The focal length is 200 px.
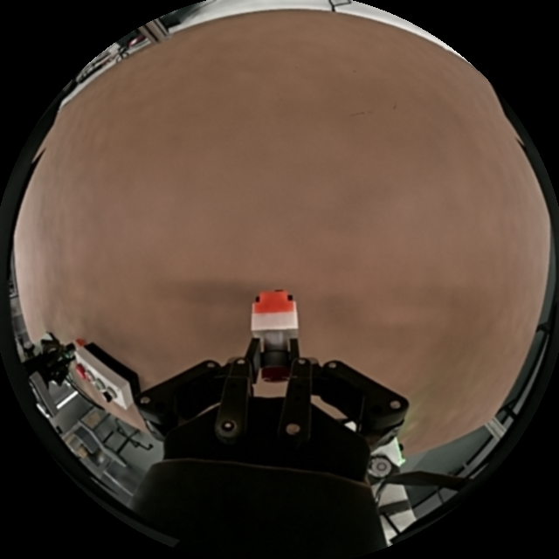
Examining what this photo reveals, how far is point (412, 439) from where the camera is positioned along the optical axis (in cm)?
31.1

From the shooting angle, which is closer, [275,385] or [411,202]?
[411,202]

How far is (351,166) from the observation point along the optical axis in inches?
9.02

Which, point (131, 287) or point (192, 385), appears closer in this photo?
point (192, 385)

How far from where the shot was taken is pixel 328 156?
0.751 feet

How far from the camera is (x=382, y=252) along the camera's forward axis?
0.247m

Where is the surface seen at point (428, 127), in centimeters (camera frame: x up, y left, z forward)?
(25.8, -25.3, 19.7)

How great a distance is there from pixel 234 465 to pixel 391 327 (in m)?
0.298

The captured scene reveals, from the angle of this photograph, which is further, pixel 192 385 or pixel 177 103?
pixel 177 103

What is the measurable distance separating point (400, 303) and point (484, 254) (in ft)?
0.719

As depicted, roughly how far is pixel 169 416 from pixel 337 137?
331 mm

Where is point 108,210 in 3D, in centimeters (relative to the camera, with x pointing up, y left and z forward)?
(13.2, 32.9, 26.7)

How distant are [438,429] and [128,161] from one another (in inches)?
37.42

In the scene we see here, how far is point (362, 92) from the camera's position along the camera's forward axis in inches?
7.84

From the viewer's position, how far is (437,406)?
288 mm

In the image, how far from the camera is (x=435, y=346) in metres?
0.263

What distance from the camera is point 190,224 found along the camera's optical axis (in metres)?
0.261
